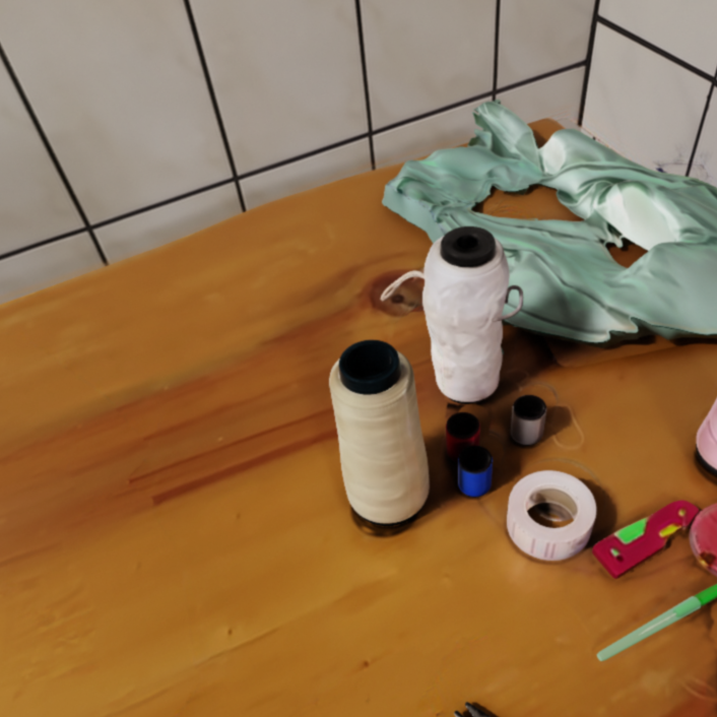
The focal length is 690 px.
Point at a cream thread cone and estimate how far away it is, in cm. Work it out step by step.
Position in the image: (398, 447)
Opposite edges: (338, 439), (420, 426)
Apparent span = sqrt((420 - 338)^2 + (439 - 426)^2) = 83 px
Real span: about 4.9 cm
Distance = focal length * real span / apparent span = 690 * 4.9 / 83 = 40.7 cm
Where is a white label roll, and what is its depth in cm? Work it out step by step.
Position in the image: (547, 541)
Opposite edges: (545, 559), (556, 471)
Apparent span = sqrt((556 - 545)^2 + (559 - 471)^2) = 89 px
Real span: about 5.7 cm
Distance = focal length * real span / apparent span = 690 * 5.7 / 89 = 44.2 cm
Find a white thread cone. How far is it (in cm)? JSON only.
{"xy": [452, 267], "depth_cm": 41.7}
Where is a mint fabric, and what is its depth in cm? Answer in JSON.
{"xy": [559, 273], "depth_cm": 55.7}
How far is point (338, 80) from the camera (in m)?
0.96
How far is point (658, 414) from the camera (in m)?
0.49
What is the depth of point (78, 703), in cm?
40.2
